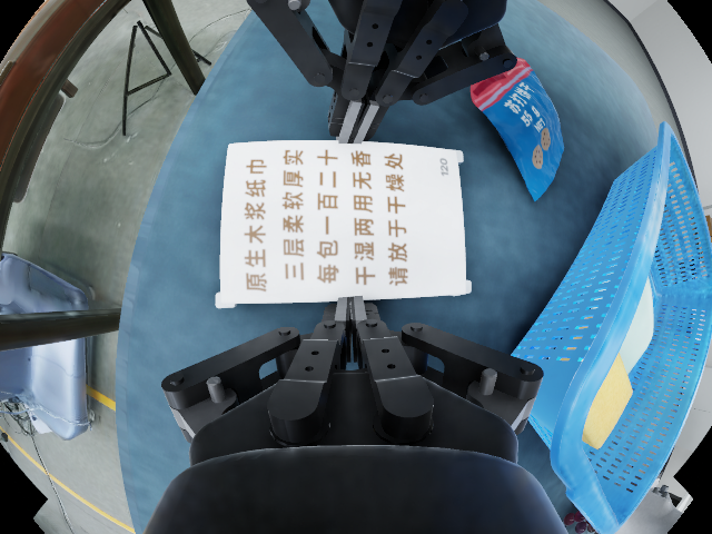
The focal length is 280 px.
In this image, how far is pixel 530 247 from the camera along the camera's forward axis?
0.653 ft

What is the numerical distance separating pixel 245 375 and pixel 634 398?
1.276ft

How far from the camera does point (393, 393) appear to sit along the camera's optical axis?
0.202 feet

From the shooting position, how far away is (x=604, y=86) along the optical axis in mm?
257

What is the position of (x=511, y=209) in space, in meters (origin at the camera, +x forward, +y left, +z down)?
(0.198, -0.123, -0.046)

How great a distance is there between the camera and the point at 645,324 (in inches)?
7.15

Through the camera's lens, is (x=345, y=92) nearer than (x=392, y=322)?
Yes

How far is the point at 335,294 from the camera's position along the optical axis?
153 millimetres

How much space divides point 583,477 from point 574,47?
0.543 metres

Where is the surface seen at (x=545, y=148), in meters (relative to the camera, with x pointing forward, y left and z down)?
(0.197, -0.169, -0.106)

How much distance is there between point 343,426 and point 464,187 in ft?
0.602

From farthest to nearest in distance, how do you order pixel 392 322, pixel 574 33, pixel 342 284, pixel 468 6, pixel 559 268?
pixel 574 33 > pixel 559 268 > pixel 392 322 > pixel 342 284 > pixel 468 6

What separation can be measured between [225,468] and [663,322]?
1.513 feet

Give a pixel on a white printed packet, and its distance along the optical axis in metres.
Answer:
(394,221), 0.159 metres

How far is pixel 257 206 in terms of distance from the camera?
0.147 m

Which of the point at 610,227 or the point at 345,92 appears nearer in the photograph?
the point at 345,92

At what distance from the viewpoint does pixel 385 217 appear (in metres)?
0.158

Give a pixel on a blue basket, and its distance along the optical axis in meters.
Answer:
[629, 208], 0.149 meters

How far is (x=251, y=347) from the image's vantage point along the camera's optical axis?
0.097 m
